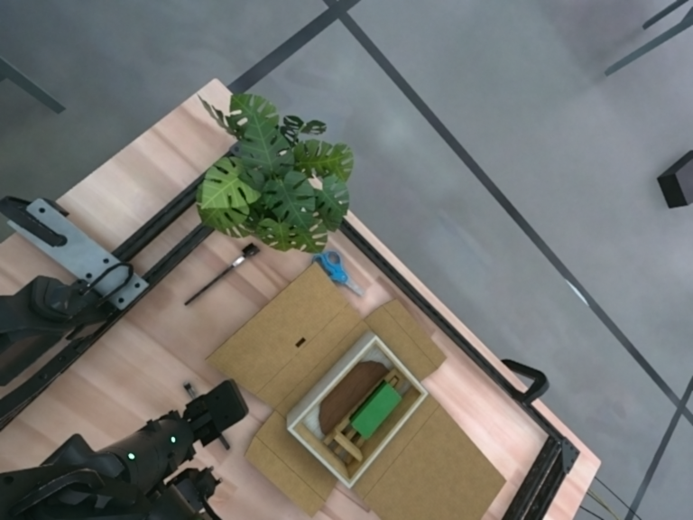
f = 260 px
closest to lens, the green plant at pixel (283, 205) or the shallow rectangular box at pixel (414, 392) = the green plant
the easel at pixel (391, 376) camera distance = 48.9 centimeters
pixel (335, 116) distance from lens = 138.0 centimeters
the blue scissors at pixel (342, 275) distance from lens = 48.4 centimeters
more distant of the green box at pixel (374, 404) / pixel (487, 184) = pixel (487, 184)
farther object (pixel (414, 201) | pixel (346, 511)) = pixel (414, 201)
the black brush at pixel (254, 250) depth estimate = 45.1 centimeters
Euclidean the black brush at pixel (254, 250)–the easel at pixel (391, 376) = 34.6 centimeters
